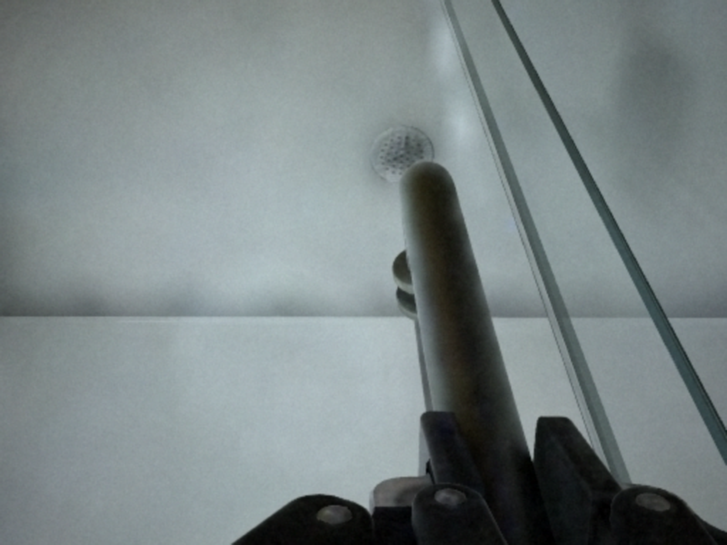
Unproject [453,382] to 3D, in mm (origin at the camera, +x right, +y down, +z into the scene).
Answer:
(21, 25, 181)

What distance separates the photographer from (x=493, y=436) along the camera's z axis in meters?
0.165

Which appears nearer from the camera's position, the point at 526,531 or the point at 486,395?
the point at 526,531

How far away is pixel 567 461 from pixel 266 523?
6.1cm

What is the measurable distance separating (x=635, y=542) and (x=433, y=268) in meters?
0.111

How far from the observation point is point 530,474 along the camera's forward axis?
6.32 inches

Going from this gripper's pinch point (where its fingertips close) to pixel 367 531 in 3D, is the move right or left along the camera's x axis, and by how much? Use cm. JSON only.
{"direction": "left", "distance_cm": 2.7}

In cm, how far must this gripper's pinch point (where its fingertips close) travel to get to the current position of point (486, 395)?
1.4

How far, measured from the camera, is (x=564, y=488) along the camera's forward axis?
147 millimetres

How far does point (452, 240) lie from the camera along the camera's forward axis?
225 millimetres

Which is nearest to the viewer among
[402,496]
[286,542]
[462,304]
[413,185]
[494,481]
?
[286,542]

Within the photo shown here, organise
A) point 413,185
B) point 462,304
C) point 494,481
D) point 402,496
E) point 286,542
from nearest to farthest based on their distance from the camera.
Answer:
point 286,542 < point 402,496 < point 494,481 < point 462,304 < point 413,185

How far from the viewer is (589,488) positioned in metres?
0.134

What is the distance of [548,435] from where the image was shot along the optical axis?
15.9cm

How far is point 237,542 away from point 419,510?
1.11 inches

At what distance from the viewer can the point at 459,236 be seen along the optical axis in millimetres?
228

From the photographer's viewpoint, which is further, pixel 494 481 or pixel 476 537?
pixel 494 481

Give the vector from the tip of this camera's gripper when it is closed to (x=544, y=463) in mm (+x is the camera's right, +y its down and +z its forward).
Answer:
(10, -1, -8)

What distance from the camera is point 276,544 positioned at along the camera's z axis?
0.355ft

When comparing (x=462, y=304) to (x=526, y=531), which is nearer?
(x=526, y=531)

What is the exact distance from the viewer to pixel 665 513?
0.121 m

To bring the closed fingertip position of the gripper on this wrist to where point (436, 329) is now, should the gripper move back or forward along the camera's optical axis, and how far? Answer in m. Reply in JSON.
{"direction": "forward", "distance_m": 0.028}

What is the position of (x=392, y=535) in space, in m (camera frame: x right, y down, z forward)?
(0.004, 0.041, 0.122)

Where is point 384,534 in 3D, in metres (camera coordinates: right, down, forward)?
(0.003, 0.040, 0.122)

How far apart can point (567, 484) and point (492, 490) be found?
0.051 feet

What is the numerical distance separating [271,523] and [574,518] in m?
0.058

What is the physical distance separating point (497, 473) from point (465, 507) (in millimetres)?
40
